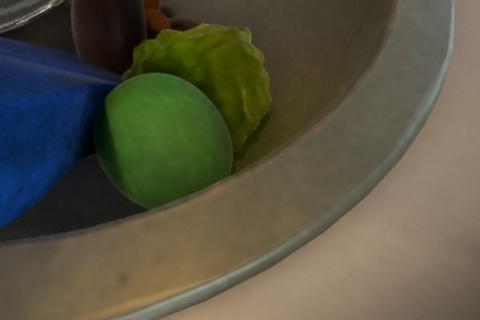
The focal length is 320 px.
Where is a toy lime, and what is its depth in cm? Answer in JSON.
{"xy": [152, 130], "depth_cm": 6.3}
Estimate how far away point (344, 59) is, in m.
0.081
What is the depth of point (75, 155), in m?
0.064
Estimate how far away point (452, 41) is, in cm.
5.6
